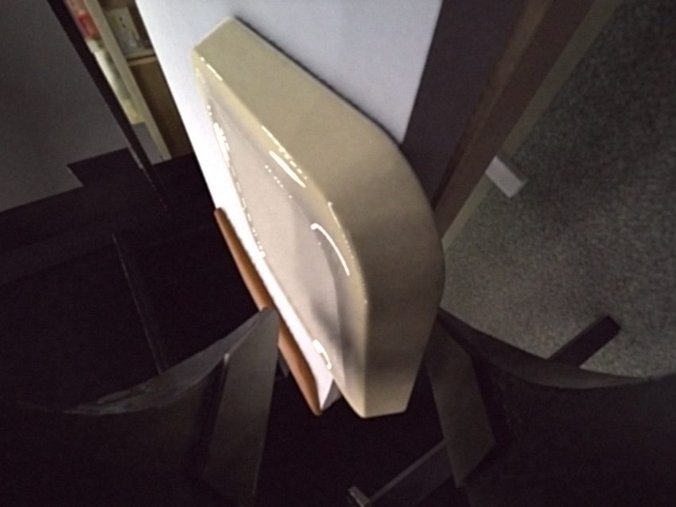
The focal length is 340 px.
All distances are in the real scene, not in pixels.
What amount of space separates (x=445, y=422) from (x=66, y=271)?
1.965 m

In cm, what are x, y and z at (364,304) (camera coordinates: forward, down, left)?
(8.1, 1.2, -0.7)

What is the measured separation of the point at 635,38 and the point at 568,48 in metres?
0.107

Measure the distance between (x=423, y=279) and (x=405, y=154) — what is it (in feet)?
0.094

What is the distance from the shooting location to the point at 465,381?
0.090m

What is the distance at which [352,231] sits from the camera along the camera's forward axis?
73mm

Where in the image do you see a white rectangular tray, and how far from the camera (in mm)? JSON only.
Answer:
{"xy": [272, 128], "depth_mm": 91}

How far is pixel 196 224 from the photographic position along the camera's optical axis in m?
1.862

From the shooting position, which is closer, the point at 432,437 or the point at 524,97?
the point at 524,97

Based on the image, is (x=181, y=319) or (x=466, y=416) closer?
(x=466, y=416)

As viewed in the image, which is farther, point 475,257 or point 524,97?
point 475,257

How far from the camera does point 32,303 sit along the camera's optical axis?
5.031ft

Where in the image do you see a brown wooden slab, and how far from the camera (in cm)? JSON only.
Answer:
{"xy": [289, 346], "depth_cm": 48.1}

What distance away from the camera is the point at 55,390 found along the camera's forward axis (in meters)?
1.366

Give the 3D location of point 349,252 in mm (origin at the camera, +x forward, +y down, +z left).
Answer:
(75, 0, -3)

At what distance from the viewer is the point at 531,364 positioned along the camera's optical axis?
2.91 inches

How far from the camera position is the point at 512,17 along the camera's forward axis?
2.32 inches

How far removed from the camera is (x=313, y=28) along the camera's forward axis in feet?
0.281

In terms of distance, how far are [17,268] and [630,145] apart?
2.088 metres
